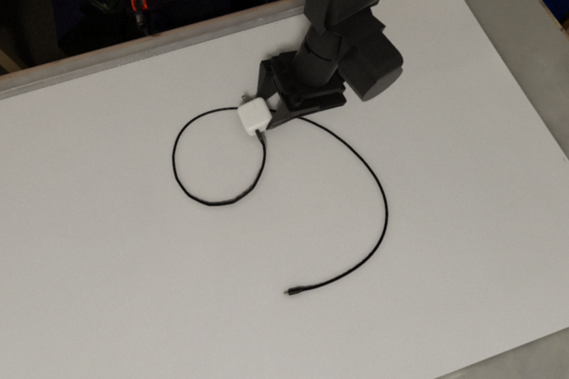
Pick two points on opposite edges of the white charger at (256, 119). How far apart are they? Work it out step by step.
True span: about 4.9 cm
Edge pixels: (248, 101), (262, 131)
Span in pixels = sqrt((262 - 248)^2 + (131 - 101)^2) = 33 px
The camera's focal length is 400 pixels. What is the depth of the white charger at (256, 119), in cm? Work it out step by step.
Distance from the camera = focal length * true span / span in pixels = 400 * 4.9 / 33 = 59.4 cm
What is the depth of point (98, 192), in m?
0.605
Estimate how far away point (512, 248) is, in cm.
55.6
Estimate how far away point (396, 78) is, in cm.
47.1
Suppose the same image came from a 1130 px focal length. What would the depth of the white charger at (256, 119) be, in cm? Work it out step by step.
Distance from the camera = focal length * true span / span in pixels = 1130 * 4.9 / 33 = 167.8 cm
